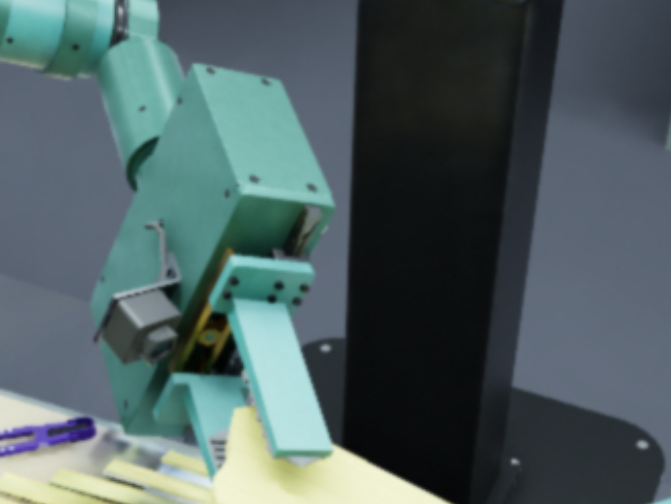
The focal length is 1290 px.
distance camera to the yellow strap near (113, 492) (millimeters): 850
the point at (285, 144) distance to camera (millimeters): 553
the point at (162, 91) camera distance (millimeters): 645
